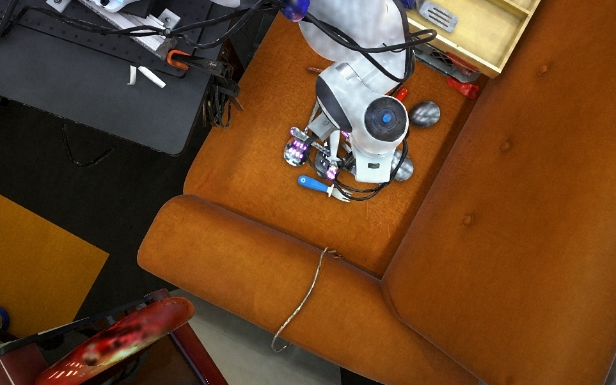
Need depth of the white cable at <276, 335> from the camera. Approx. 1.013 m
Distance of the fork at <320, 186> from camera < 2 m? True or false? True
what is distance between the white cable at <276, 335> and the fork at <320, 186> Approx. 0.361 m
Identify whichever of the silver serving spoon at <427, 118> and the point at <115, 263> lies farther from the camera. The point at <115, 263>
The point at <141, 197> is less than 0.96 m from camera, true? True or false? False
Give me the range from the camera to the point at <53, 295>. Approx. 1.627 m
